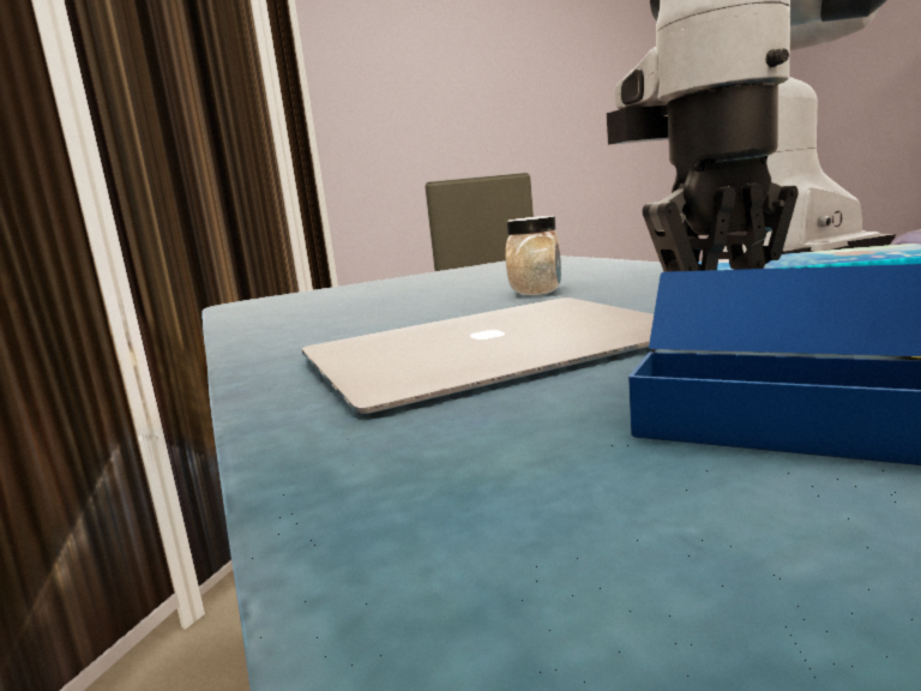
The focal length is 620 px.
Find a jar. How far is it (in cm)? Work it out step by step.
Position in the image: (524, 276)
Endpoints: (530, 234), (536, 295)
Span in pixels = sqrt((536 - 530)^2 + (295 - 234)^2) = 61 px
Physical span: about 8.0 cm
Depth = focal length * physical span / span in pixels = 620 * 8.0 / 61 = 81.3 cm
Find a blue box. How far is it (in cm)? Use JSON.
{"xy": [799, 394], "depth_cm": 28.0}
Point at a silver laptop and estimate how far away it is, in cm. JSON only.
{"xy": [558, 325], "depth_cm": 55.9}
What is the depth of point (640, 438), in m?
0.324
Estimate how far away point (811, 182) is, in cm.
87.5
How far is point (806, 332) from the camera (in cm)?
32.1
